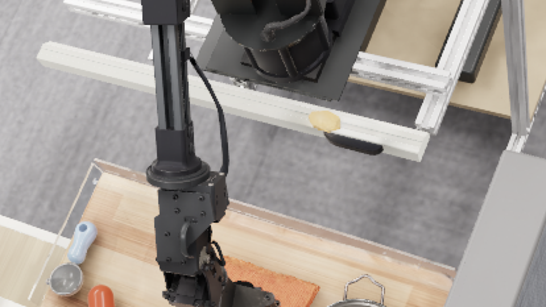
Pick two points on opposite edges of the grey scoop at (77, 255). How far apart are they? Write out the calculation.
True size ≈ 8.2 cm
Opposite edges: (58, 294), (93, 225)
Size in pixels = sqrt((93 - 58)^2 + (294 - 225)^2) = 77 px
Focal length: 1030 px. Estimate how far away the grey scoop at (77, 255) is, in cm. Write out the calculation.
Distance from the camera = focal length * true size / size in pixels = 1030 * 8.2 / 77 = 109.7 cm
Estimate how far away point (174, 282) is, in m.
0.871
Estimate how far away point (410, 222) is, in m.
1.608
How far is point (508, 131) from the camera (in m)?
1.604
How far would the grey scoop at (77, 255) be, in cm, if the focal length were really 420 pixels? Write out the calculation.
Distance from the camera = focal length * true size / size in pixels = 420 * 8.2 / 77 = 44.7 cm
